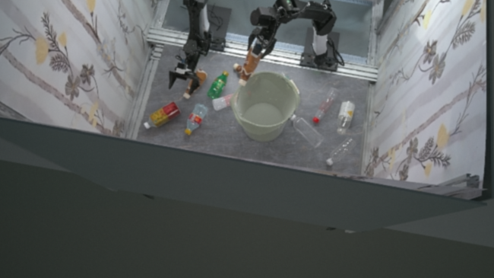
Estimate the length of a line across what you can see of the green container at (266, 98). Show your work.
Actual size ≈ 29.5 cm
Opposite edges: (241, 124), (287, 78)
Size in pixels = √((287 − 241)² + (124 − 78)²) = 65 px
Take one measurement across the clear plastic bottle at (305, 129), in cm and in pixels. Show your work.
Actual size ≈ 18.2 cm
Opposite edges: (294, 118), (320, 143)
Size in pixels = √((320 − 294)² + (143 − 118)²) = 36 px
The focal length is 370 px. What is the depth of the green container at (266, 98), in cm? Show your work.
Depth = focal length × actual size ÷ size in pixels = 370 × 29.5 ÷ 65 = 167.9 cm
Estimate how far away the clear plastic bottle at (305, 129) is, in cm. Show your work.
Depth = focal length × actual size ÷ size in pixels = 370 × 18.2 ÷ 36 = 187.1 cm
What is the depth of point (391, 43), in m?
1.854
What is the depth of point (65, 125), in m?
1.346
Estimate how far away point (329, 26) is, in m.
1.580
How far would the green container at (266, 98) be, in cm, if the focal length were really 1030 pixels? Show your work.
Depth = focal length × actual size ÷ size in pixels = 1030 × 29.5 ÷ 65 = 467.5 cm
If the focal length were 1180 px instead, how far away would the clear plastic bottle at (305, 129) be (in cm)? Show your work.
Depth = focal length × actual size ÷ size in pixels = 1180 × 18.2 ÷ 36 = 596.6 cm
